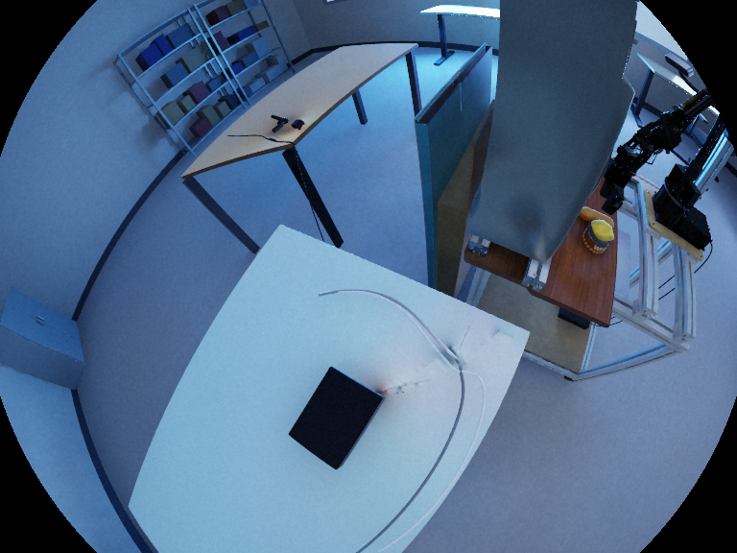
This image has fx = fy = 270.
lens-to-pixel column 554, row 357 distance	34.2 inches
pixel column 445, row 93 z distance from camera	20.5 inches
foreground pick, pixel column 619, row 268 vs pixel column 556, row 324	pixel column 619, row 268
pixel column 568, row 369–pixel column 554, row 357 distance	3.5 inches
pixel column 586, row 364 distance to camera	32.3 inches
estimated depth of pixel column 568, row 369	32.8 inches
distance pixel column 557, row 368 to pixel column 445, row 93	41.7 inches
